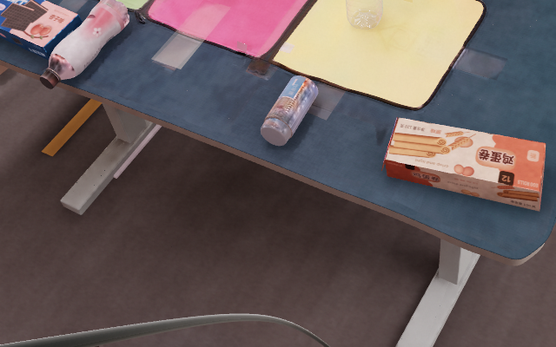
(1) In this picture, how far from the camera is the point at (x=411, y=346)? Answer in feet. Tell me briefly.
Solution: About 5.9 feet.
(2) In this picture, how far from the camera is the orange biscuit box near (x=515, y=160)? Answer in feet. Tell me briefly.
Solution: About 3.8 feet.
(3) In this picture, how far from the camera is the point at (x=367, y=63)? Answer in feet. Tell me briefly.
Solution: About 4.5 feet.
